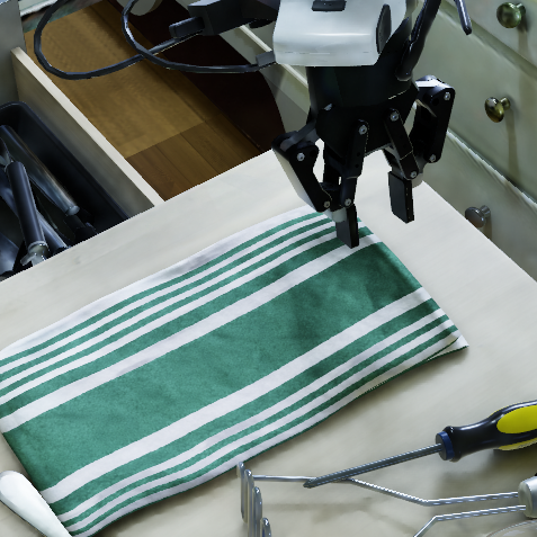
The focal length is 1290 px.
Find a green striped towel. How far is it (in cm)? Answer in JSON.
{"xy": [231, 324], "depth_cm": 94.6}
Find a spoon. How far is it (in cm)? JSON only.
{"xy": [16, 501], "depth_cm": 84.6}
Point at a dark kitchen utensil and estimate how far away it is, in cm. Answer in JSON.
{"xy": [43, 178], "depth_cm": 127.6}
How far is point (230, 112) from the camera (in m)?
2.474
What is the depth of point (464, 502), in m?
0.822
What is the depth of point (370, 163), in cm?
107.0
